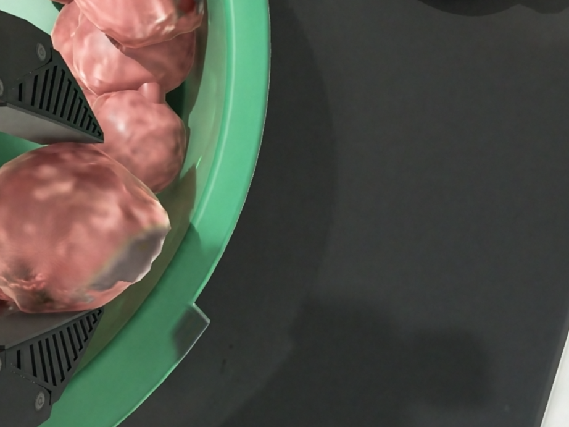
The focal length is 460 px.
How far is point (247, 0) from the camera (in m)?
0.210
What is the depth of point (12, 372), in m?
0.131
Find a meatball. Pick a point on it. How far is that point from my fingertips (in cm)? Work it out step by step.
Where the fingertips would meet: pixel (79, 222), depth ≈ 20.1 cm
Meatball: pixel (74, 194), depth ≈ 15.9 cm
Forward = object depth - fingertip depth = 15.9 - 20.1 = -4.2 cm
Right of the fingertips ≈ 1.5 cm
Down from the fingertips ≈ -1.2 cm
Distance = √(forward² + right² + down²) = √((-4.2)² + 1.5² + (-1.2)²) = 4.6 cm
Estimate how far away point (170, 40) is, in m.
0.263
